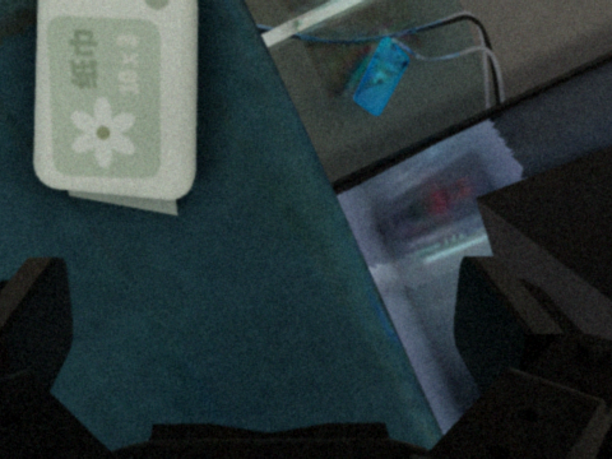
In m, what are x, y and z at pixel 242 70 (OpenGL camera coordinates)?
(-0.024, 0.060, -0.258)

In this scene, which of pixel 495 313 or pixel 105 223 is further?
pixel 105 223

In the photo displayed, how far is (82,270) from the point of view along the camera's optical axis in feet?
0.90

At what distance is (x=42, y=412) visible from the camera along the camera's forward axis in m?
0.08

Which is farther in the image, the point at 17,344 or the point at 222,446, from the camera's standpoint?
the point at 17,344

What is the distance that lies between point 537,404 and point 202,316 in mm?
214

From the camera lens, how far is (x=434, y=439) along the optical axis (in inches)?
12.38

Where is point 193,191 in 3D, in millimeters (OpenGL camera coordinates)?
(-45, 15, -270)

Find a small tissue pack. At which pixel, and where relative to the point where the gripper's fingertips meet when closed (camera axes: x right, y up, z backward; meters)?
(92, 151), offset (-0.067, 0.041, -0.085)

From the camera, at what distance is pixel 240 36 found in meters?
0.26

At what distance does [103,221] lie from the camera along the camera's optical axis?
270mm

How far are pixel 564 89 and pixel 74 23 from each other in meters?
0.70

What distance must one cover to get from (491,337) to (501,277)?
1.3 centimetres

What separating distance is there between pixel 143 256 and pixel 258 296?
0.164 ft

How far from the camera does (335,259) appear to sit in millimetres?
284

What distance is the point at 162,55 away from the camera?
0.23 m

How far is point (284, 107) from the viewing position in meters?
0.26

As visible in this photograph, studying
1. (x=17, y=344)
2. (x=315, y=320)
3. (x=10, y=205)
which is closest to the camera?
(x=17, y=344)
